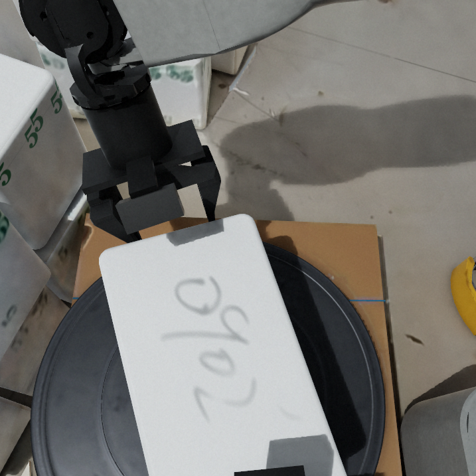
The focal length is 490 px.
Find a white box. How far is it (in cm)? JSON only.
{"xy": [225, 295], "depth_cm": 42.2}
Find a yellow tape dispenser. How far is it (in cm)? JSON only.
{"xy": [475, 305], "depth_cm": 77.7}
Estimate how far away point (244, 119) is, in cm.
93.2
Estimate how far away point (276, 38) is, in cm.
101.8
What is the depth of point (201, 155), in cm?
40.3
